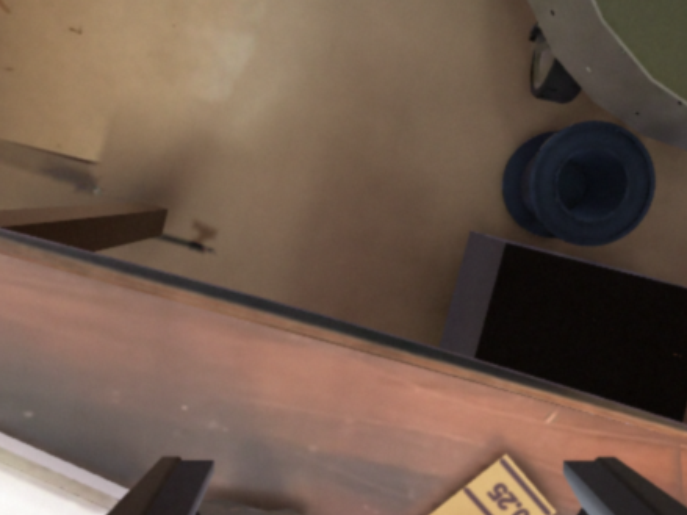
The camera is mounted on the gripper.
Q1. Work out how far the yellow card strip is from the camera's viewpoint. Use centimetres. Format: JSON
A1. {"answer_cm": 28.9}

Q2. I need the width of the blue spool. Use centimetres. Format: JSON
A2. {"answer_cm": 14.8}

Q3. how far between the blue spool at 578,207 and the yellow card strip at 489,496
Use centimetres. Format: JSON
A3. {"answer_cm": 78.6}

